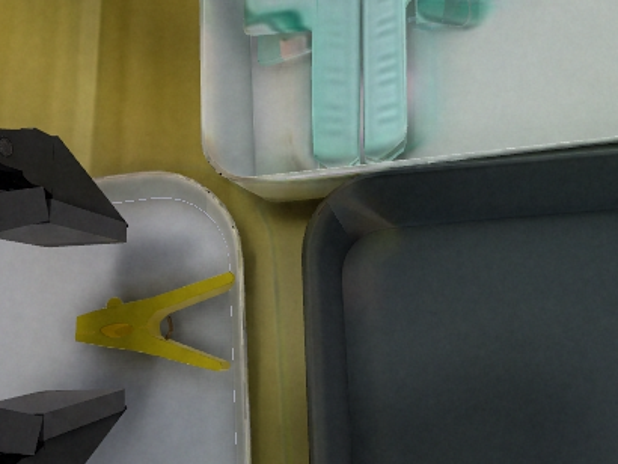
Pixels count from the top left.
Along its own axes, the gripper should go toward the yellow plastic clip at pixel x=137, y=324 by 0.6 cm to the right and 0.3 cm down.
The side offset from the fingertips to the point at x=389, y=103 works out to 9.4 cm to the right.
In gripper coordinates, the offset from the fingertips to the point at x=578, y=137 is 16.1 cm to the right, 6.3 cm up and 3.7 cm forward.
